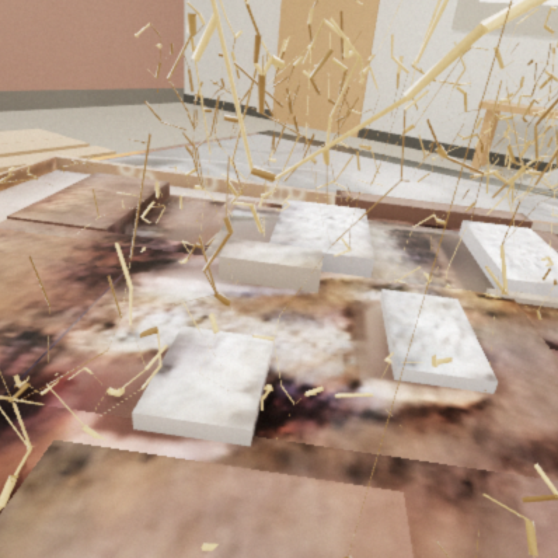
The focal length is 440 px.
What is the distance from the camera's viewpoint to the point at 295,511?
96mm

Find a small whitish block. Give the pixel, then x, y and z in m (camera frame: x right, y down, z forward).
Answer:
[243, 359], at (-0.010, 0.023, 0.134)

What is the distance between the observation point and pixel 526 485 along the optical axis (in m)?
0.109

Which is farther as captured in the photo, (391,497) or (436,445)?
(436,445)

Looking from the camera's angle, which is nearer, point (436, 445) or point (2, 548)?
point (2, 548)

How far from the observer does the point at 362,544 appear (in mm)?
90

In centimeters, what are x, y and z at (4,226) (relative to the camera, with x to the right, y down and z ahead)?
(-14.6, -3.0, 24.1)

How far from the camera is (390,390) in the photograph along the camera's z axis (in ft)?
0.458

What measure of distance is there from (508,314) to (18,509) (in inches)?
7.09

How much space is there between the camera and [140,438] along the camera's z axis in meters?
0.113

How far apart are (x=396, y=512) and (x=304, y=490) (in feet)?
0.065

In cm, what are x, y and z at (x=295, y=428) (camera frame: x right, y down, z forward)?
(0.5, 4.0, 12.3)

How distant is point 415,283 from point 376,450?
10.4 centimetres

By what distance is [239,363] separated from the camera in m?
0.132

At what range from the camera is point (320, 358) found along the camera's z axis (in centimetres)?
15.1

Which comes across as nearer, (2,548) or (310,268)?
(2,548)

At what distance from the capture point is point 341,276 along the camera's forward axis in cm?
20.5

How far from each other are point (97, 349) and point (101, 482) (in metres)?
0.056
